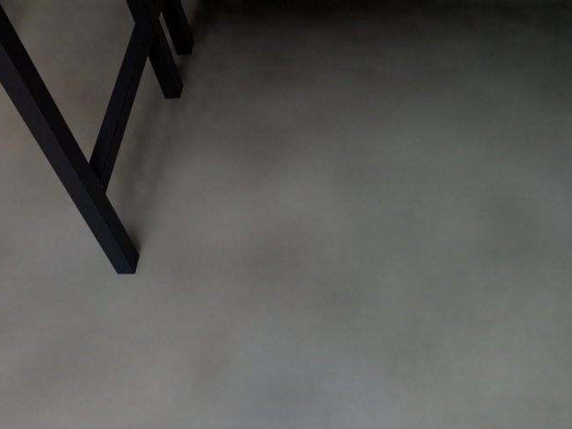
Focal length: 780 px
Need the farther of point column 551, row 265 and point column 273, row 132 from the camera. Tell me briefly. Farther: point column 273, row 132
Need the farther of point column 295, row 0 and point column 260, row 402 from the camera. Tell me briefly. Farther: point column 295, row 0
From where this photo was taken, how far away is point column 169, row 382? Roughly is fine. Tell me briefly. 0.91m from the camera.
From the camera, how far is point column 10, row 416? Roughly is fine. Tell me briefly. Close to 0.91m.
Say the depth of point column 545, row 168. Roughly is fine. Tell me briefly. Roughly 1.00m.
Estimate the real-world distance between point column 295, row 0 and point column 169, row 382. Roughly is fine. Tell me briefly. Best guess: 0.69m.
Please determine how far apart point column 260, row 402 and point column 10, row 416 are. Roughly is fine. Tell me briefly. Around 0.30m.
